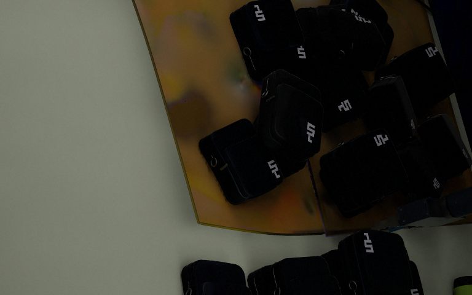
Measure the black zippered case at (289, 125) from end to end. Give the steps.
Physical span ≈ 19.0 cm
Endpoints: (286, 159), (295, 76)
Span in the image = √((295 − 286)² + (159 − 76)²) = 83 px
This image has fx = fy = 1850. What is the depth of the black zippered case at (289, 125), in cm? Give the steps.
Depth = focal length × physical span / span in the image = 1850 × 19.0 / 83 = 423.5 cm
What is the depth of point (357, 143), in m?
4.027
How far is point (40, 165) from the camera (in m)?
3.649
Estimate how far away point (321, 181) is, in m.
4.119
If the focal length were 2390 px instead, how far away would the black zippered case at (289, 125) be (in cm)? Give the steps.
Depth = focal length × physical span / span in the image = 2390 × 19.0 / 83 = 547.1 cm
